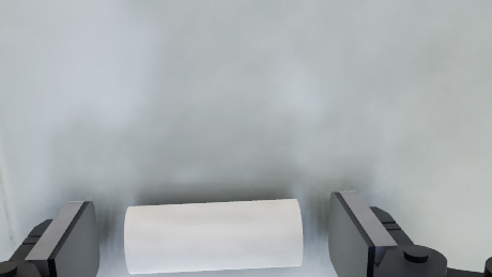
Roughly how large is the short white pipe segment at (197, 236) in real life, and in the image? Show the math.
True size ≈ 4.8 cm
Edges: (124, 240), (302, 232)
Size in the image = √((302 - 124)² + (240 - 232)²) = 178 px
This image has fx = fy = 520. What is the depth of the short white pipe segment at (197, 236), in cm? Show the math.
Depth = focal length × true size / size in the image = 520 × 4.8 / 178 = 14.0 cm
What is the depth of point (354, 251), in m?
0.126
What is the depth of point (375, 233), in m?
0.120
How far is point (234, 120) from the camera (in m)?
0.148
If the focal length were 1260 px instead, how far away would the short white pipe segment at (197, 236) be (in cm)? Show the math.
Depth = focal length × true size / size in the image = 1260 × 4.8 / 178 = 34.0 cm
